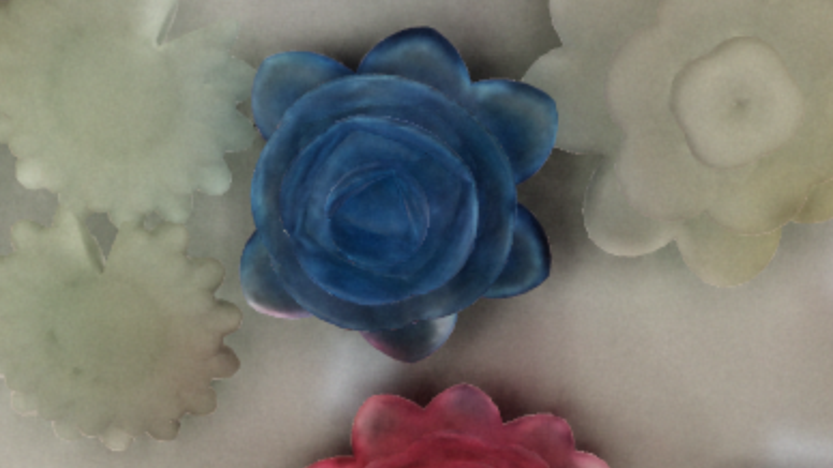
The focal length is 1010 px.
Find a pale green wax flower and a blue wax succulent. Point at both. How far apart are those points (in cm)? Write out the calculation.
Pale green wax flower: at (82, 46), depth ≈ 10.0 cm
Blue wax succulent: at (331, 200), depth ≈ 8.9 cm
Difference across the image ≈ 3.1 cm
Depth difference = 10.0 − 8.9 = 1.1 cm
Total distance = √(difference across the image² + depth difference²) = √(3.1² + 1.1²) = 3.3 cm
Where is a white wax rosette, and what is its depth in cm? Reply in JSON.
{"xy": [685, 121], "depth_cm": 9.4}
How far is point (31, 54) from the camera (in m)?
0.099
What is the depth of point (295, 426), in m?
0.116
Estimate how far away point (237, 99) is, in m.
0.102
